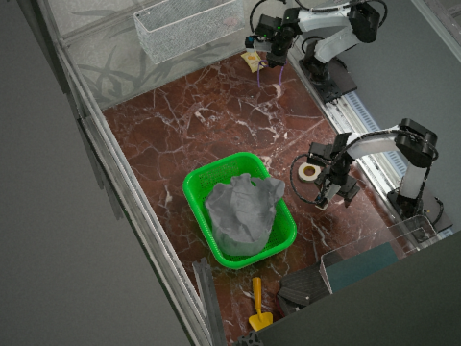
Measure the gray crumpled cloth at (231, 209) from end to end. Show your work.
Real span ≈ 23.6 cm
Opposite edges: (204, 200), (272, 223)
Span in pixels = √((272 − 204)² + (223 − 200)²) = 72 px
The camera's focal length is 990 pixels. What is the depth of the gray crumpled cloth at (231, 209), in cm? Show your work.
Distance from the camera = focal length × real span ÷ span in pixels = 990 × 23.6 ÷ 72 = 324.5 cm
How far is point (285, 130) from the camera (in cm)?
335.4
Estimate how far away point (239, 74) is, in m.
3.489
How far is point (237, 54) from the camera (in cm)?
353.8
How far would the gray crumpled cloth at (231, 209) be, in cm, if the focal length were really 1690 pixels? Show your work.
Distance from the camera = focal length × real span ÷ span in pixels = 1690 × 23.6 ÷ 72 = 553.9 cm
